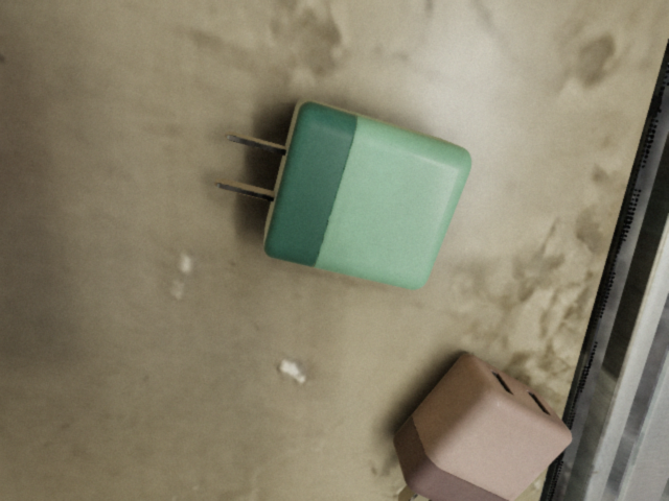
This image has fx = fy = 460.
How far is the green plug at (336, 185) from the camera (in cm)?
11.4
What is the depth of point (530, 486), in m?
0.20
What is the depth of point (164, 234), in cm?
13.9
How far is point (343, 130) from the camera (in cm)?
10.8
